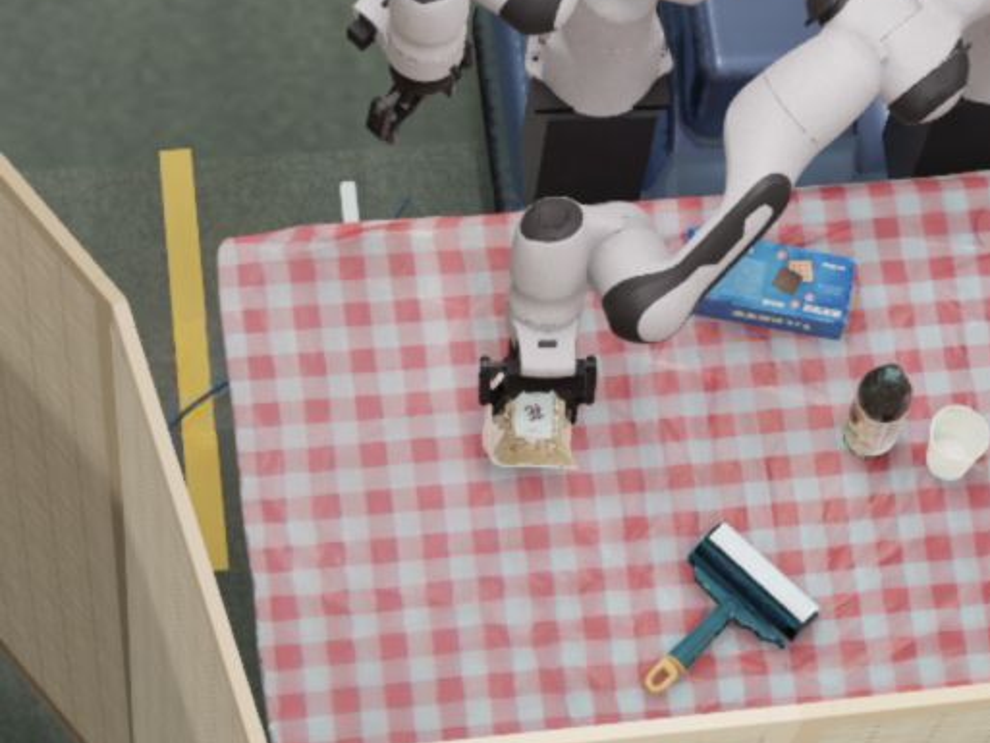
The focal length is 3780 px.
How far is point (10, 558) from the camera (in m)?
4.68
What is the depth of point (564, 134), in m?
4.79
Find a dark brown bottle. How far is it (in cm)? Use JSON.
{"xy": [865, 413], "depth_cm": 449.9}
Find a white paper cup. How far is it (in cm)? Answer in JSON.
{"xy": [954, 439], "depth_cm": 463.2}
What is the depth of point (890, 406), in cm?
447.5
